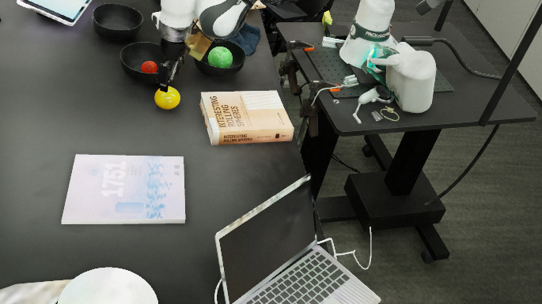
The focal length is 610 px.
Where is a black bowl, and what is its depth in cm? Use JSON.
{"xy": [112, 19], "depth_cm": 209.7}
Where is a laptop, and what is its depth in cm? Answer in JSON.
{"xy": [315, 294], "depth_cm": 141.8}
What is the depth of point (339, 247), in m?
2.511
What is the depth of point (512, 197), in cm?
299.4
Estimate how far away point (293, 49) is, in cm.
205.5
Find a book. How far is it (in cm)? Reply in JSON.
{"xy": [254, 113], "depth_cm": 183.2}
